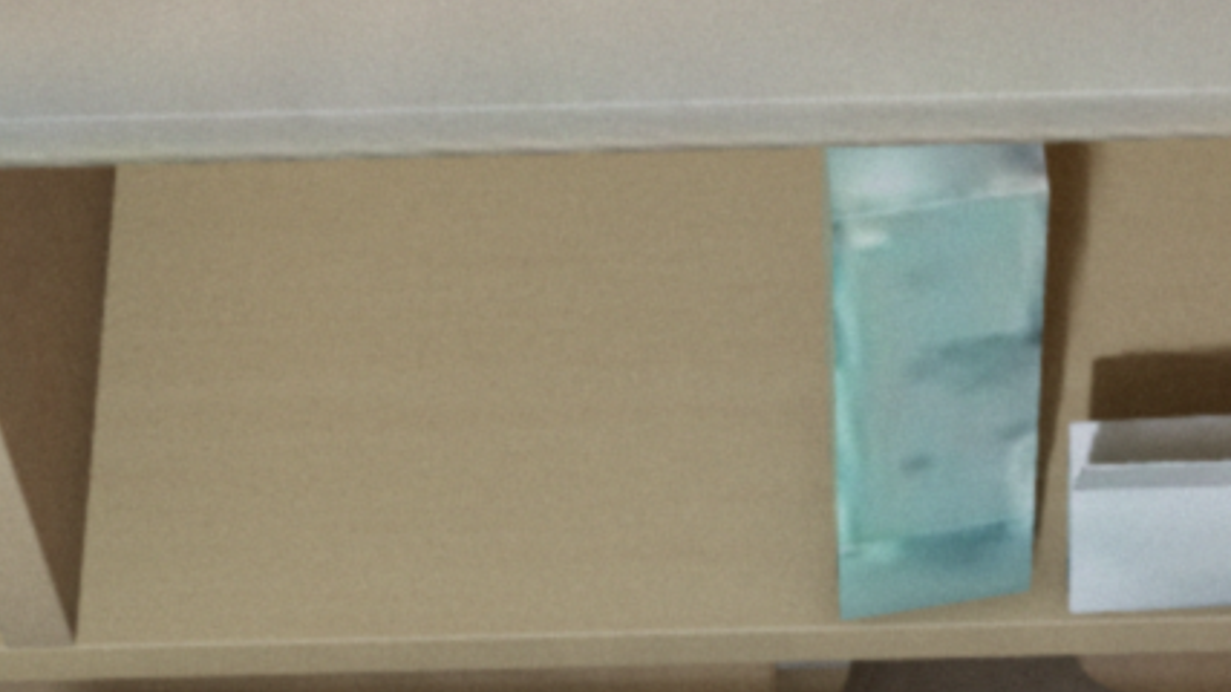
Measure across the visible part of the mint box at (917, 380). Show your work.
Actual size ≈ 5.3 cm
Edges: (827, 383), (1040, 377)
Size in the image = √((1040 − 827)² + (383 − 377)²) = 213 px
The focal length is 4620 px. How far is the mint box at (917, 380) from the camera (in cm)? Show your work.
Distance = focal length × actual size / size in the image = 4620 × 5.3 / 213 = 115.0 cm
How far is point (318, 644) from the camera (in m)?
1.248
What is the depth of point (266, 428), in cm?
128.3
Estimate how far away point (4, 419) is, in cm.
115.7
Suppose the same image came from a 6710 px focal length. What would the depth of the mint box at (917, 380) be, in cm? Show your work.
Distance = focal length × actual size / size in the image = 6710 × 5.3 / 213 = 167.0 cm
